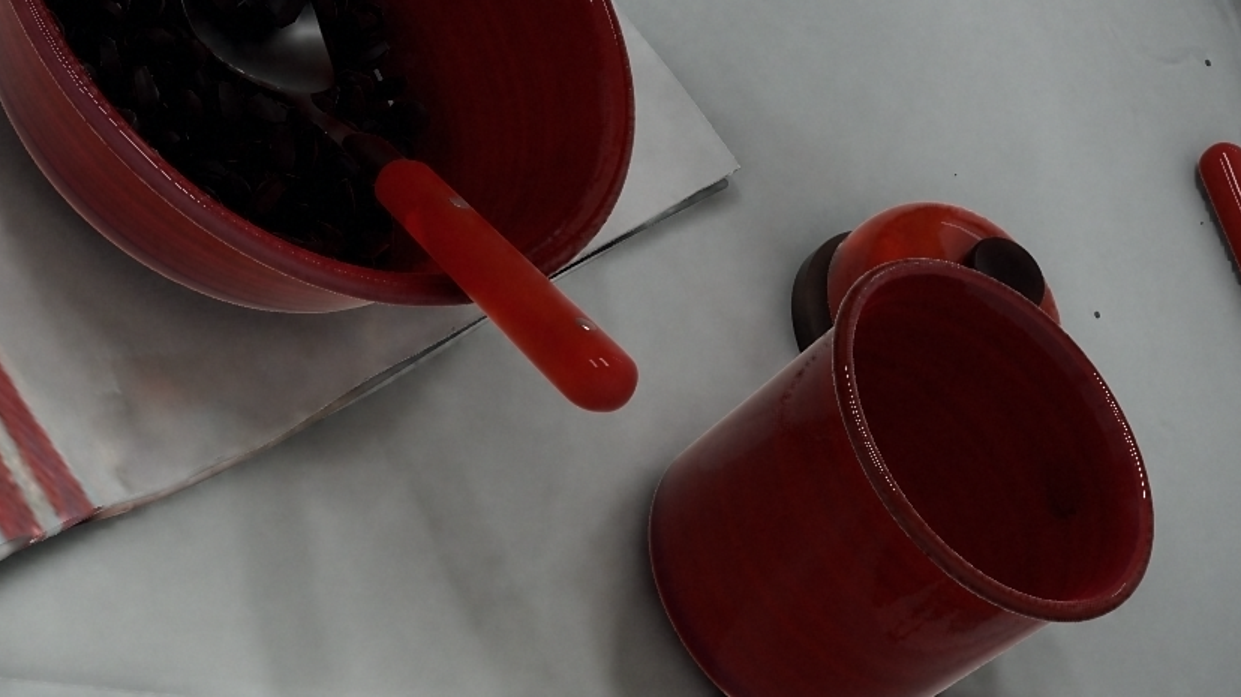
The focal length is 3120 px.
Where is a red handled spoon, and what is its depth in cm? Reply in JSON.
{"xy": [579, 352], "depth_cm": 60.0}
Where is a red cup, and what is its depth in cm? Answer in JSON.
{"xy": [774, 576], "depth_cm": 68.4}
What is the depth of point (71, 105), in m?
0.62
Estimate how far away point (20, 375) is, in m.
0.63
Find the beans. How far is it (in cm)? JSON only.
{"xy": [358, 90], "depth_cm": 71.6}
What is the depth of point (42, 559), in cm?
61.9
